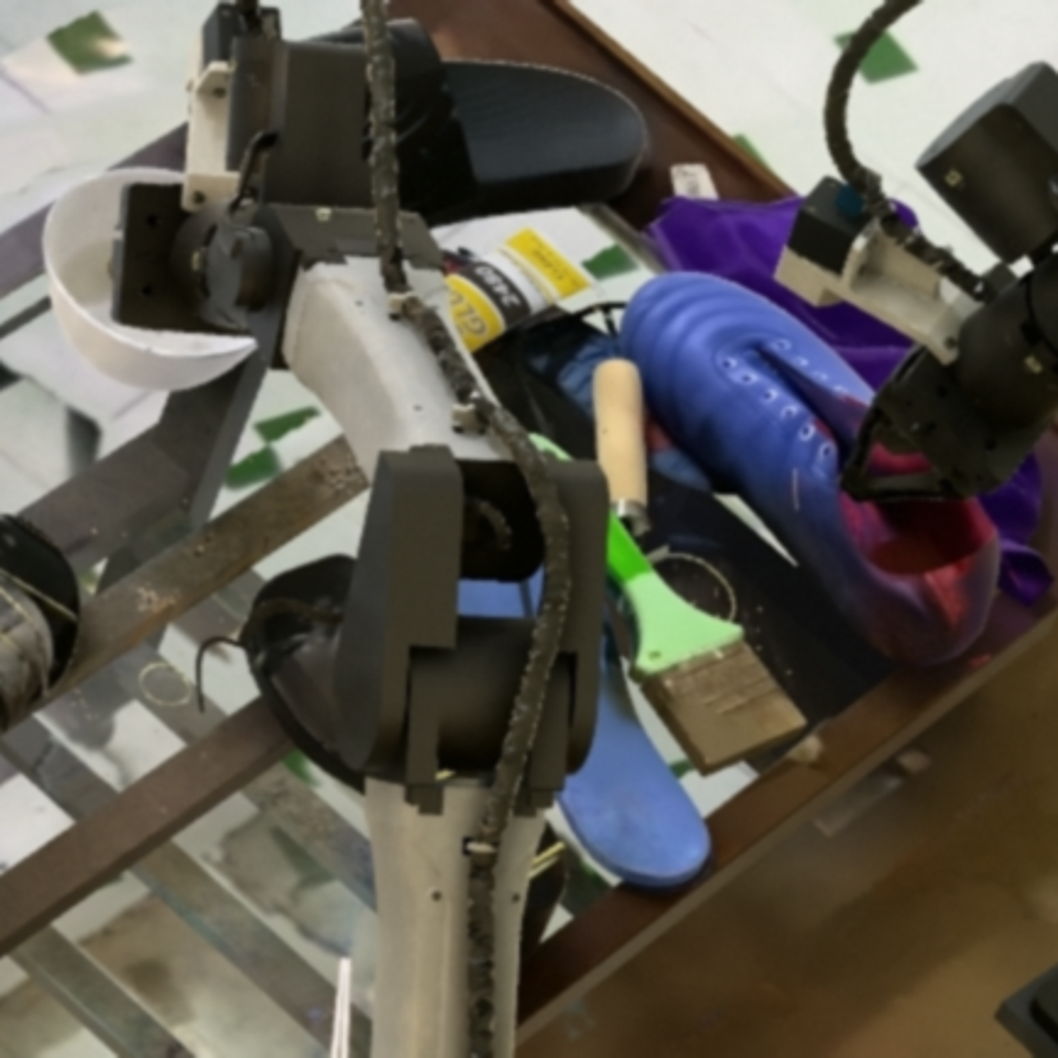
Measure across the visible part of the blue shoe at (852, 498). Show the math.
True size ≈ 24.2 cm
Endpoints: (644, 282), (980, 631)
Apparent size = √((980 − 644)² + (631 − 282)²) = 484 px
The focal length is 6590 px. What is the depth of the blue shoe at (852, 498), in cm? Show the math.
Distance from the camera = focal length × true size ÷ apparent size = 6590 × 24.2 ÷ 484 = 329.5 cm
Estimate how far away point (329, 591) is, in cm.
300.6
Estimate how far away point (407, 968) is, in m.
2.578
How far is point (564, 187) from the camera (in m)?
3.227
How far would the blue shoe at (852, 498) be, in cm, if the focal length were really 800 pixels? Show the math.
Distance from the camera = focal length × true size ÷ apparent size = 800 × 24.2 ÷ 484 = 40.0 cm
